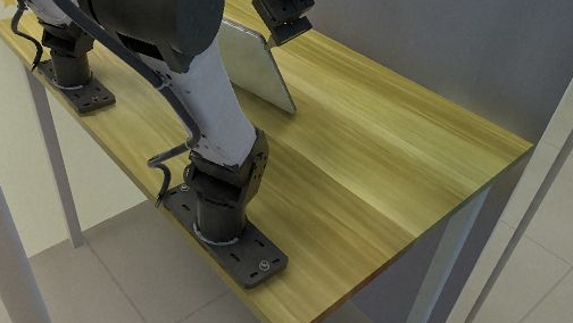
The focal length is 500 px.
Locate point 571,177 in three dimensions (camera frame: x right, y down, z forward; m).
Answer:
(1.119, 0.067, 2.067)

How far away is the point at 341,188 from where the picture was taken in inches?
30.15

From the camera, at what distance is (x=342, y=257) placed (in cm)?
65.9

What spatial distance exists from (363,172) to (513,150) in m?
0.277

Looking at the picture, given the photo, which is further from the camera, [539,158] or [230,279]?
[539,158]

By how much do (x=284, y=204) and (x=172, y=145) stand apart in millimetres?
220

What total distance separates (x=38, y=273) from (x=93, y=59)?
2.610 ft

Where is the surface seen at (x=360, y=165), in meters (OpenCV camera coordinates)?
(0.117, 0.007, 0.813)

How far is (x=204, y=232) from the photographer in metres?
0.637

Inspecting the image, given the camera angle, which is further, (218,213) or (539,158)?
(539,158)

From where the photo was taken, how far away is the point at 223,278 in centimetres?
63.3

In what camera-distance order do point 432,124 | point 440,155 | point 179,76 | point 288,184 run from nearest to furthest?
point 179,76
point 288,184
point 440,155
point 432,124

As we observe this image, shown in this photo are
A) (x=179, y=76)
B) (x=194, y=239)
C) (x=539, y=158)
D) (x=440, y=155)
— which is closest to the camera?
(x=179, y=76)

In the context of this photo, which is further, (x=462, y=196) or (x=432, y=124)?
(x=432, y=124)

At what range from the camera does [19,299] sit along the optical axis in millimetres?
211

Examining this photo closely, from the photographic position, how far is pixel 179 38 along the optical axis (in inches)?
13.69

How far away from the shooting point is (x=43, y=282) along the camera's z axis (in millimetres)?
1441

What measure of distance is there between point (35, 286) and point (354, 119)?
744 millimetres

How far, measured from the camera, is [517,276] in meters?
1.638

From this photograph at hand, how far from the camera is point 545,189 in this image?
98.8 centimetres

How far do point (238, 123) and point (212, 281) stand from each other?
1067 mm

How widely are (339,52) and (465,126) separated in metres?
0.328

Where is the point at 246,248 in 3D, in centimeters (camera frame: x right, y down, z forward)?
(-5.2, 11.1, 63.5)
